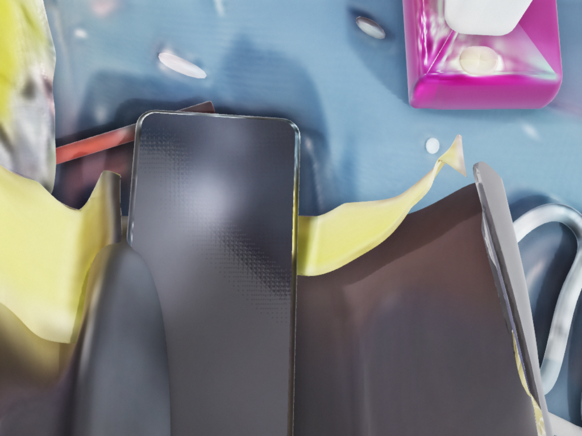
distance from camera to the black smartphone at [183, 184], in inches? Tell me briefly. Roughly 20.5 inches.
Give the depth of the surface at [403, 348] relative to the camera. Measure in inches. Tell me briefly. I'd say 19.5 inches.
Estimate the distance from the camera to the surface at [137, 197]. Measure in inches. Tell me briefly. Close to 20.3 inches.
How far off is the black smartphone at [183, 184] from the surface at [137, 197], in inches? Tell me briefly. Close to 0.8 inches.
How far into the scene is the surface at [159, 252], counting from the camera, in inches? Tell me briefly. Close to 20.0 inches.
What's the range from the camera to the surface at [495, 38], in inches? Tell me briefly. I'd estimate 20.7 inches.
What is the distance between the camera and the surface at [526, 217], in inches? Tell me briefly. Somewhere near 20.9 inches.
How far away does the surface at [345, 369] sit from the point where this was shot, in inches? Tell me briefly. It's 20.3 inches away.
